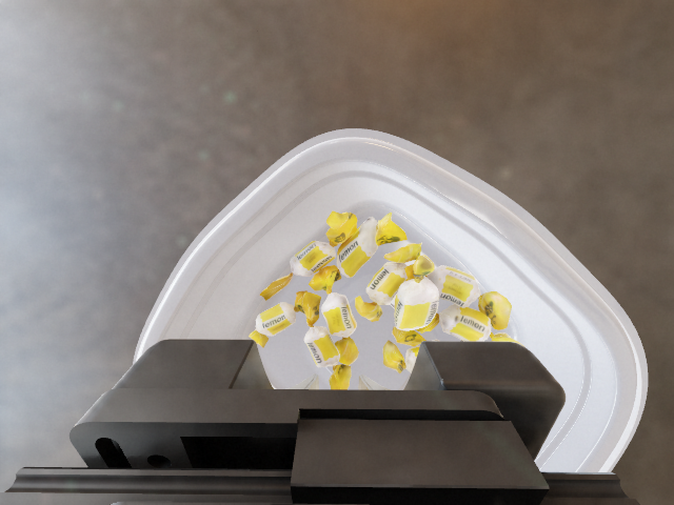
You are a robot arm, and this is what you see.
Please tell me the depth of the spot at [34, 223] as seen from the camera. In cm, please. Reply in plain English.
Its depth is about 18.4 centimeters.
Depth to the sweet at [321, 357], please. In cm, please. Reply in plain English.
I'd say 14.5 centimeters.
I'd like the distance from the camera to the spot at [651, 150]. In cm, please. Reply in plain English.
Roughly 13.7 centimeters.
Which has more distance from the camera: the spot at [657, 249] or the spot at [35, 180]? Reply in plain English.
I'd go with the spot at [35, 180].
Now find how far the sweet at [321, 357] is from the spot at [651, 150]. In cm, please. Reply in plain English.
Looks like 20.1 centimeters.
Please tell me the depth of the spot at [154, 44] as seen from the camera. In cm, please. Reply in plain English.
That's 16.9 centimeters.
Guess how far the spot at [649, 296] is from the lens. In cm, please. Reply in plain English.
The depth is 13.9 centimeters.
